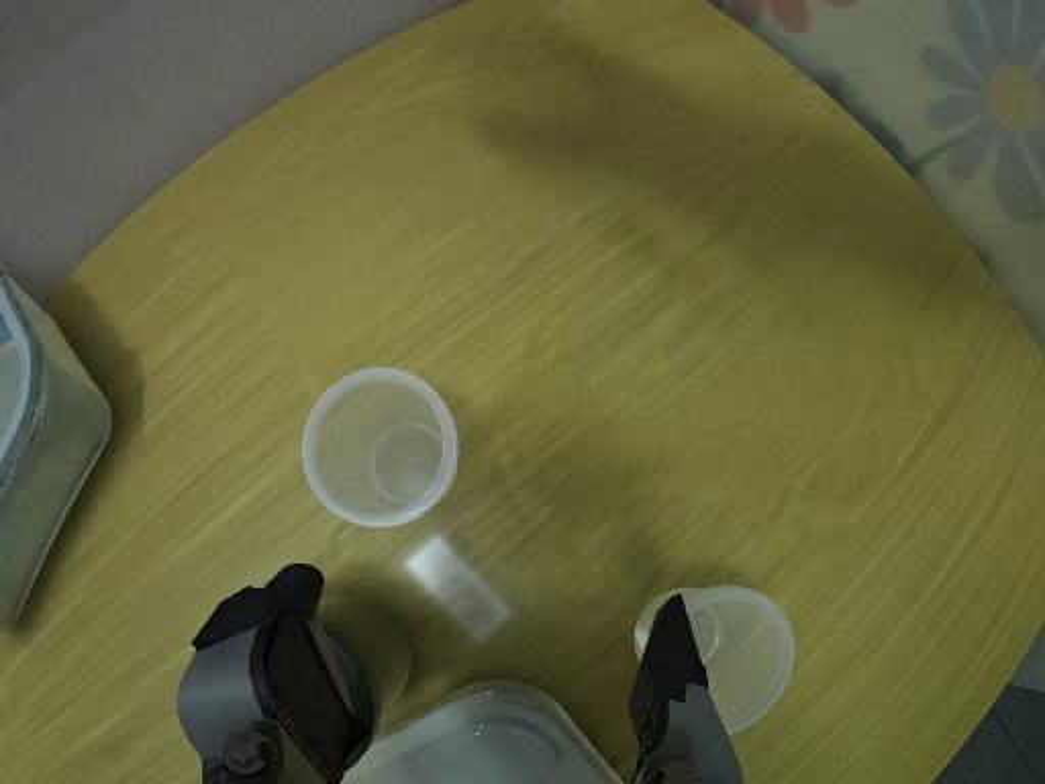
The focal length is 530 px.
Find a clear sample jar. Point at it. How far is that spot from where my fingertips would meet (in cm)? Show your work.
Where the fingertips would meet: pixel (492, 608), depth ≈ 12.5 cm
Clear sample jar: pixel (376, 474), depth ≈ 17.7 cm
Forward = object depth - fingertip depth = 17.7 - 12.5 = 5.2 cm
Right of the fingertips ≈ -4.3 cm
Down from the fingertips ≈ -2.6 cm
Straight-line distance = sqrt(forward^2 + right^2 + down^2) = sqrt(5.2^2 + (-4.3)^2 + (-2.6)^2) = 7.2 cm
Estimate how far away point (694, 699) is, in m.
0.092
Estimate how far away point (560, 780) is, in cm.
18.8
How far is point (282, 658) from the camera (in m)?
0.083
